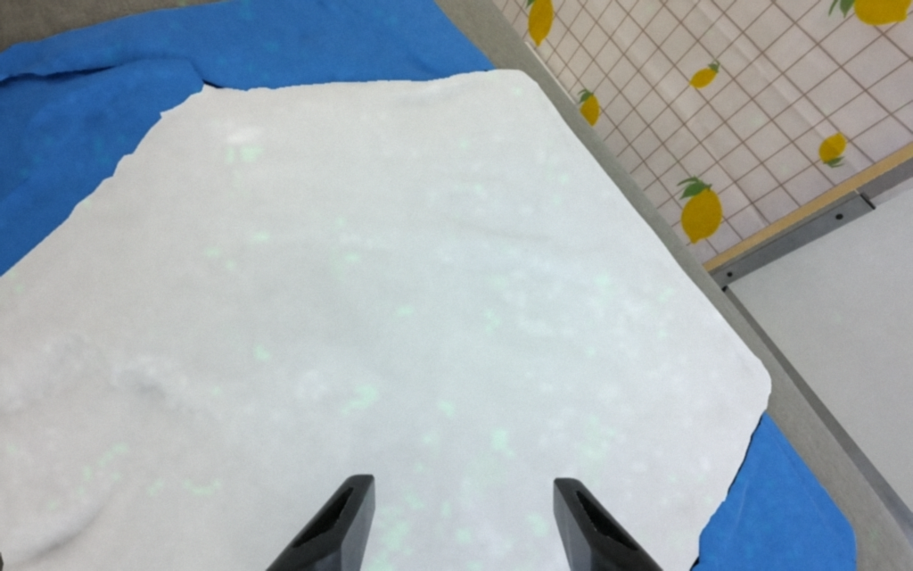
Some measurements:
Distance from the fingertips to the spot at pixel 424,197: 6.8 inches.
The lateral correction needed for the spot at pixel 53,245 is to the left.
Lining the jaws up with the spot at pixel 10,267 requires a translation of 6.7 inches to the left and 1.6 inches up.
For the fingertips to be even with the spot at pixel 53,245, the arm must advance 3.1 inches.
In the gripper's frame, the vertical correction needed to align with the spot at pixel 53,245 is 1.9 inches up.
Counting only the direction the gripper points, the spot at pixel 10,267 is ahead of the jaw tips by 2.7 inches.
